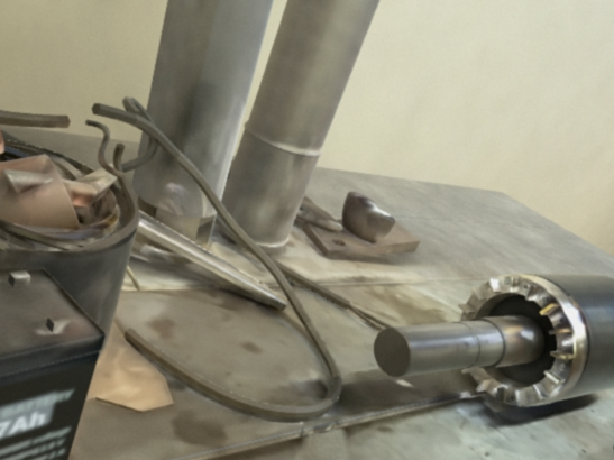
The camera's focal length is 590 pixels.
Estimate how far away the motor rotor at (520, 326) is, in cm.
52.3
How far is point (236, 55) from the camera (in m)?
0.51
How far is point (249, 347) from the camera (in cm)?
49.7
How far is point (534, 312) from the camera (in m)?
0.54
